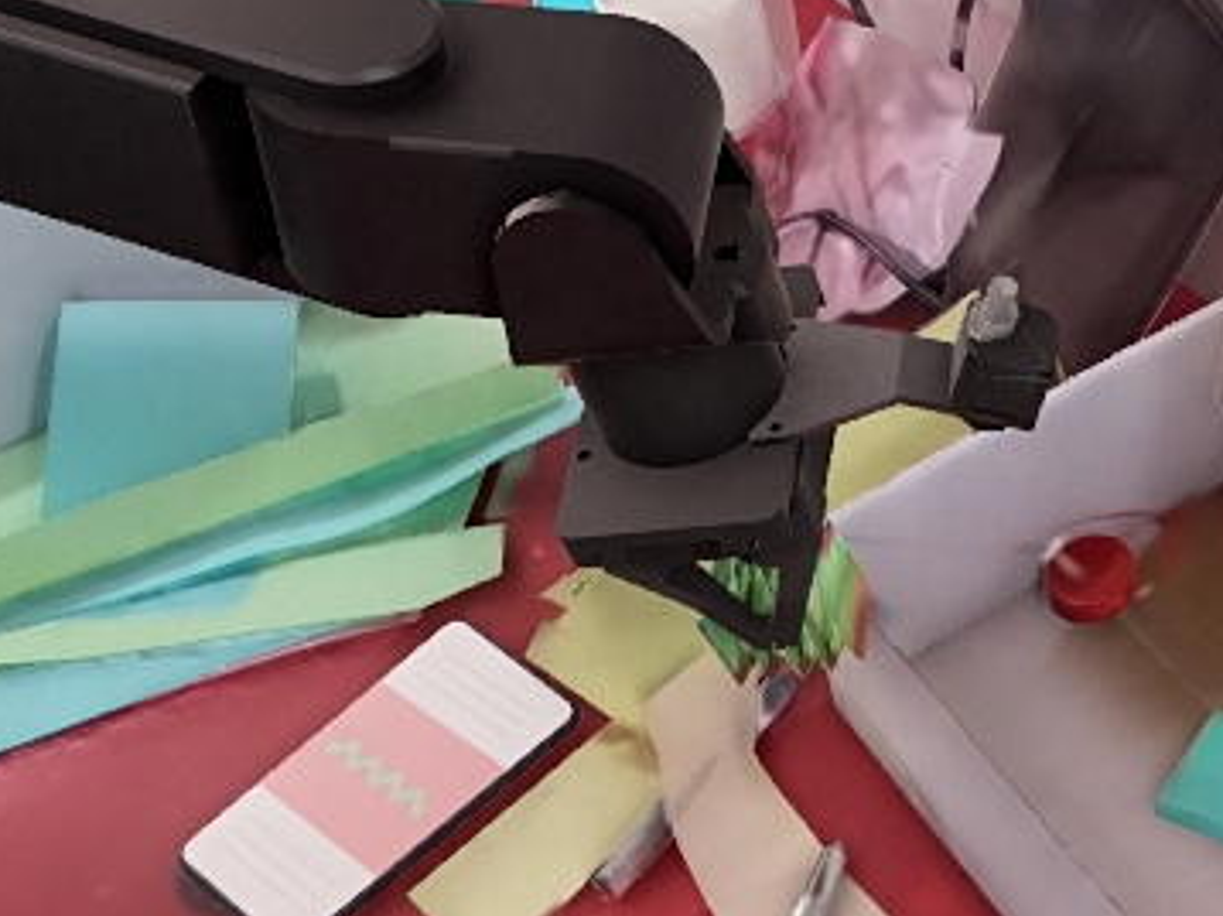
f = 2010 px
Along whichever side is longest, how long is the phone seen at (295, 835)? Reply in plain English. The span of the phone seen at (295, 835) along its longest direction is 145 millimetres.
